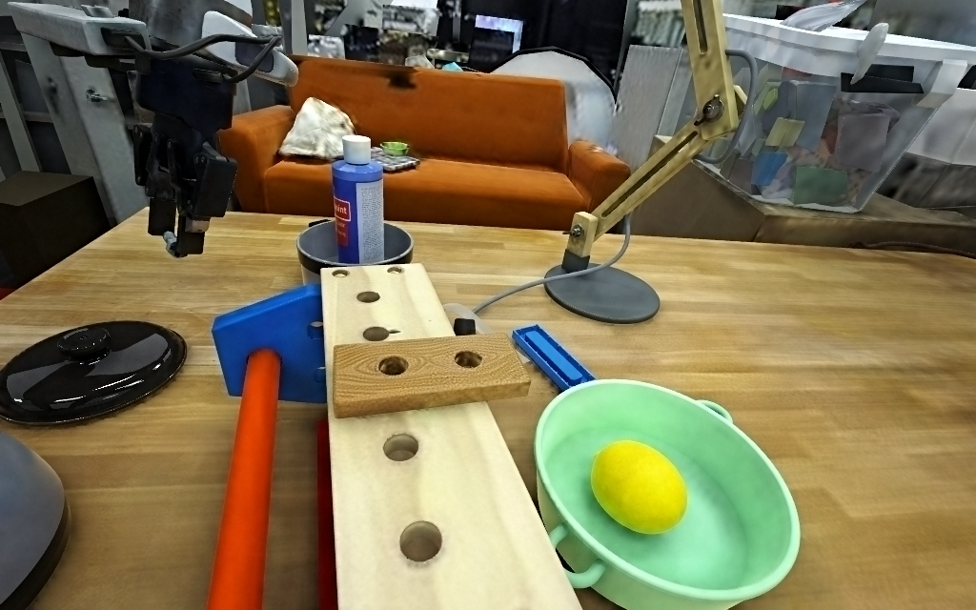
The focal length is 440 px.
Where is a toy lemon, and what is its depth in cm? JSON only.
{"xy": [623, 492], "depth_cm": 26.7}
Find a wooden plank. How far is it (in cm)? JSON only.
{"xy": [424, 385], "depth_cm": 19.6}
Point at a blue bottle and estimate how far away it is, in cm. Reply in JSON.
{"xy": [355, 235], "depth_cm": 46.4}
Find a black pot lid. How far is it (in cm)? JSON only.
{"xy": [37, 376], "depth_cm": 32.5}
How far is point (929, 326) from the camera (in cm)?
59.9
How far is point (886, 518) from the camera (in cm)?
32.2
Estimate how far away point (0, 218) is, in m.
1.544
